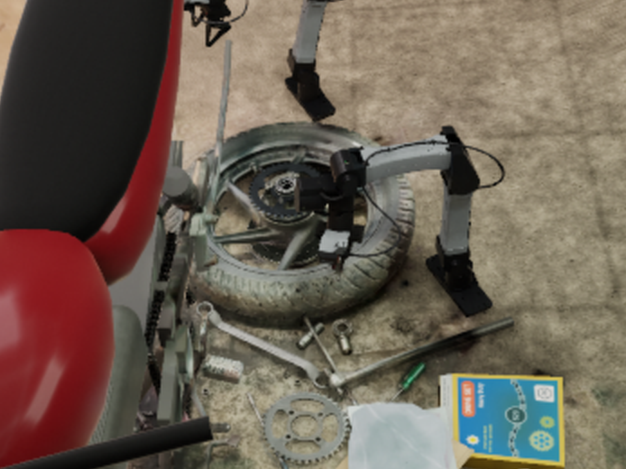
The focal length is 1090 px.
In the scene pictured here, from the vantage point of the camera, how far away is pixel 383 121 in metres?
3.084

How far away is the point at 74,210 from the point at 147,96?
0.920ft

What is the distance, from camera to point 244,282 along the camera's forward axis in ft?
8.353

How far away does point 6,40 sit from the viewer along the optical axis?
345.2 cm

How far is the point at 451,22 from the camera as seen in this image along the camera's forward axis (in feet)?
11.047

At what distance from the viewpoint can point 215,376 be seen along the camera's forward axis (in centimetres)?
208.6

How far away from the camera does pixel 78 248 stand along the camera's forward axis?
5.120ft

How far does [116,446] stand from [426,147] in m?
1.354

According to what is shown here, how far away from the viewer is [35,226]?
5.241 ft

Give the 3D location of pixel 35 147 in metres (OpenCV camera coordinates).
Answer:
(-0.445, -0.141, 1.725)

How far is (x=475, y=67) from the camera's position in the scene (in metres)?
3.218

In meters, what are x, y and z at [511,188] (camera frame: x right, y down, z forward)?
(0.506, -0.115, 2.880)

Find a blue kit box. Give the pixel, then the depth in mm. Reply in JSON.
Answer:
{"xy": [525, 437], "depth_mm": 2307}

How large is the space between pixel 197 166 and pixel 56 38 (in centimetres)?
58.9

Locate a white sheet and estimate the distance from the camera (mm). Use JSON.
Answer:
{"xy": [419, 442], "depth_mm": 2304}

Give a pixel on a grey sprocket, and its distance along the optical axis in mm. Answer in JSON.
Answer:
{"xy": [334, 410], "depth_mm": 2426}
